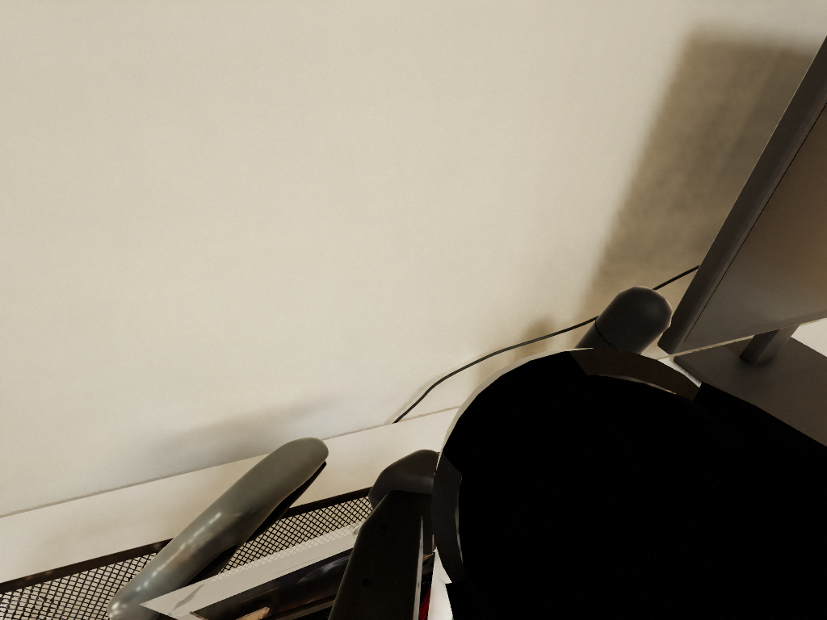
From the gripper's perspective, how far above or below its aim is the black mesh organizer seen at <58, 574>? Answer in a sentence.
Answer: You need 97 mm down.
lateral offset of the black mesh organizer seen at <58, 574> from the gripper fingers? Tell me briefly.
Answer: Something like 150 mm left.
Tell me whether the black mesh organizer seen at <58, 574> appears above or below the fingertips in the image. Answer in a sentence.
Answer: The black mesh organizer seen at <58, 574> appears below the fingertips in the image.
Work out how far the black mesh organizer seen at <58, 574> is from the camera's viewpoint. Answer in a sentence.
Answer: I'd estimate 164 mm.
